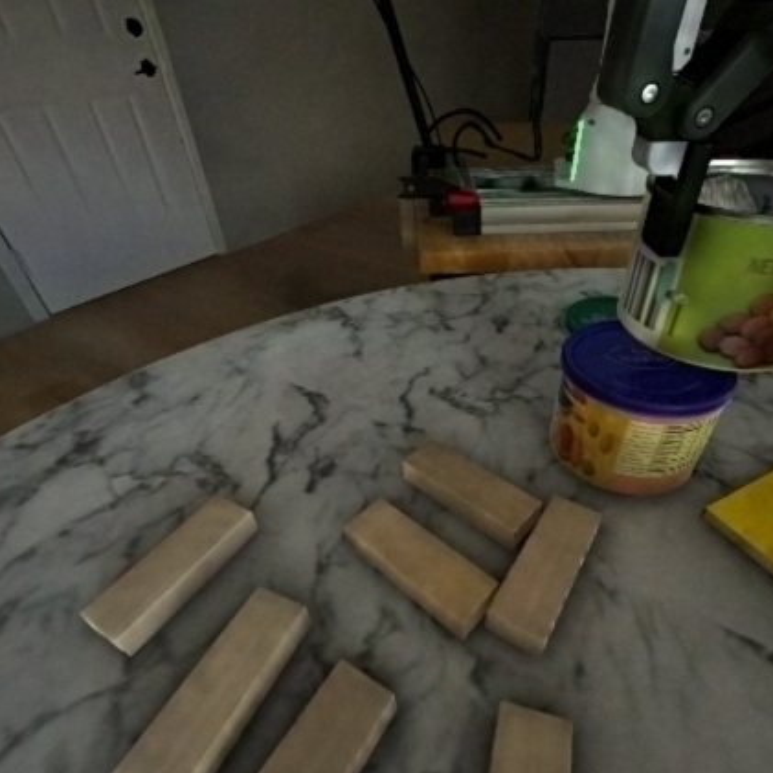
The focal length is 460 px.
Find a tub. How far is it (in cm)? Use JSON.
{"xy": [601, 432], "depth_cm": 23.8}
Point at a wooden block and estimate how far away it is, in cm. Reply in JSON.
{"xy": [544, 581], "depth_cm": 20.2}
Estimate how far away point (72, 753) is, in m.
0.170
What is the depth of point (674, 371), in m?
0.239
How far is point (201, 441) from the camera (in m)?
0.301
